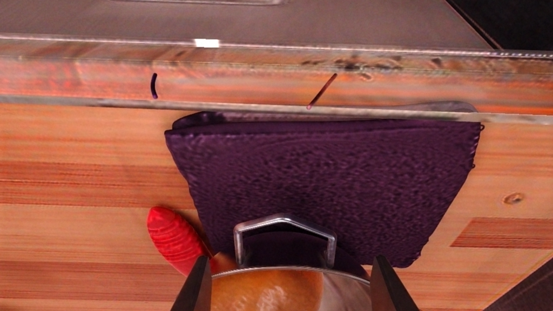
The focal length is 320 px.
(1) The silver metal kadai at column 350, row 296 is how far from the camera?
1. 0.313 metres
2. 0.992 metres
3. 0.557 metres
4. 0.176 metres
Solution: 4
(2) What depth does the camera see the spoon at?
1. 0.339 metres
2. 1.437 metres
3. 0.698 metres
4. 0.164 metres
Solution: 4
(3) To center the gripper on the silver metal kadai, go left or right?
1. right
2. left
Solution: 1
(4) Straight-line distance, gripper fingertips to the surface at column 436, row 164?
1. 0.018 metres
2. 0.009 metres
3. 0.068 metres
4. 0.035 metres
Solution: 3
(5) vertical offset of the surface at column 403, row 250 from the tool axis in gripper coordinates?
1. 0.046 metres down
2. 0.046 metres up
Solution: 1
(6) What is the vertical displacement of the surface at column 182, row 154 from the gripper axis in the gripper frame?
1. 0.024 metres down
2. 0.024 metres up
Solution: 2
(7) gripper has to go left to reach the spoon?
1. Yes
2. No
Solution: 1
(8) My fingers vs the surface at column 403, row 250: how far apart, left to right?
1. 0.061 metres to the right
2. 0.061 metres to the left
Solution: 1
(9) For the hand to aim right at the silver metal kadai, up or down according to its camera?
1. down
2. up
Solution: 1
